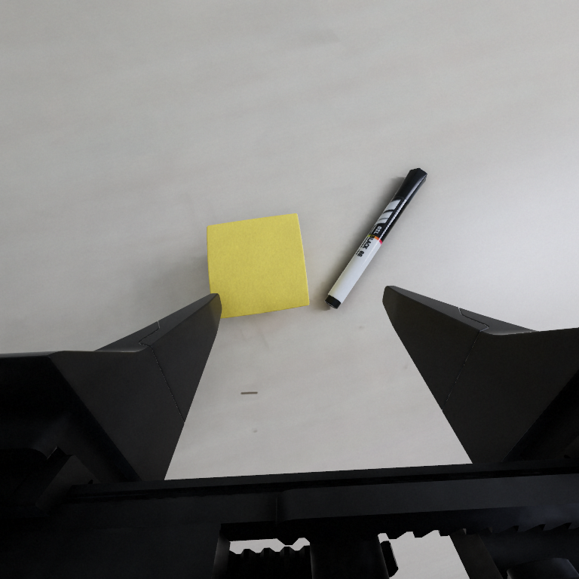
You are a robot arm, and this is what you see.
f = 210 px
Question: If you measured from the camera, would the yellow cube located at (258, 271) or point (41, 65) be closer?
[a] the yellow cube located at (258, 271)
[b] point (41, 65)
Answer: [a] the yellow cube located at (258, 271)

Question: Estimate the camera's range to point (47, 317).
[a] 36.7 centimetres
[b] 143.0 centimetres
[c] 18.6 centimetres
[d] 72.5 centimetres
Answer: [c] 18.6 centimetres

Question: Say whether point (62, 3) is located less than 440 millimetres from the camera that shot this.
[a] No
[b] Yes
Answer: [b] Yes

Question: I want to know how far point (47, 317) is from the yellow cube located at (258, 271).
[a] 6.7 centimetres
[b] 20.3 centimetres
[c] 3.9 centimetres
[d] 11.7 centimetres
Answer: [b] 20.3 centimetres

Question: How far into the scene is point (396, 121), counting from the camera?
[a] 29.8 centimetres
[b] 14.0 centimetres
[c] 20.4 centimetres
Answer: [c] 20.4 centimetres

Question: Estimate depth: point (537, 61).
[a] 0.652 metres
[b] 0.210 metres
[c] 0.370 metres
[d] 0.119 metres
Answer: [b] 0.210 metres

